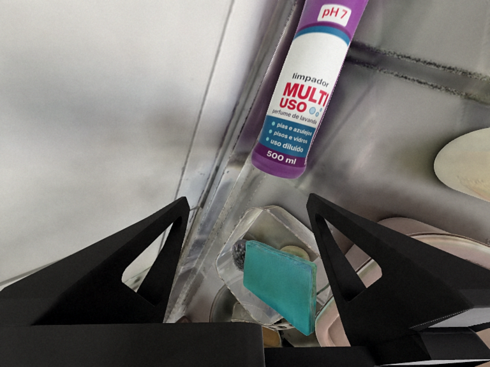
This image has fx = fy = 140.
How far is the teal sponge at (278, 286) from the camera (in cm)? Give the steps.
Actual size ~ 10.8 cm
Edges: (243, 273), (316, 301)
Size in the image = sqrt((316 - 243)**2 + (301 - 273)**2) = 78 px
Distance = focal length * actual size / size in the image = 140 * 10.8 / 78 = 19.4 cm
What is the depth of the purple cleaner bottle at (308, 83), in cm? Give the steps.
Actual size ~ 5.2 cm
Edges: (280, 73), (332, 92)
Size in the image = sqrt((332 - 280)**2 + (92 - 73)**2) = 55 px
Distance = focal length * actual size / size in the image = 140 * 5.2 / 55 = 13.2 cm
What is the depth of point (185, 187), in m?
0.219
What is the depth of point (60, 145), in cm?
9.6
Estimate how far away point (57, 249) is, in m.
0.135
